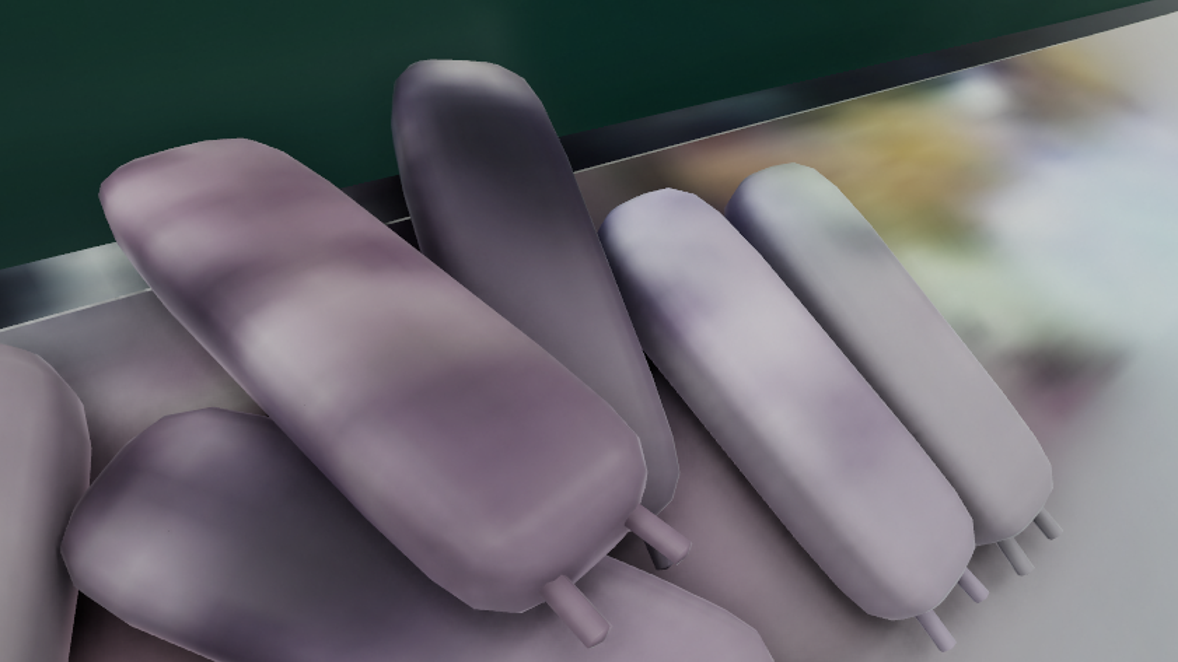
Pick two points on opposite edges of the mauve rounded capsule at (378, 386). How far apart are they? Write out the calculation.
True size: about 2.9 cm
Edges: (309, 460), (469, 290)
Apparent size = sqrt((469 - 309)^2 + (460 - 290)^2) = 233 px
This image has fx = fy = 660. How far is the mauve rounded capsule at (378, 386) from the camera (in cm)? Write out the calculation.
Depth = focal length * true size / apparent size = 660 * 2.9 / 233 = 8.2 cm
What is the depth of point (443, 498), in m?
0.068
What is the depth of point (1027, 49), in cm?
26.2
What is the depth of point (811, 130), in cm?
18.1
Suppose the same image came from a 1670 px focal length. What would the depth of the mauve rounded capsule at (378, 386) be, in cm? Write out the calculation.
Depth = focal length * true size / apparent size = 1670 * 2.9 / 233 = 20.8 cm
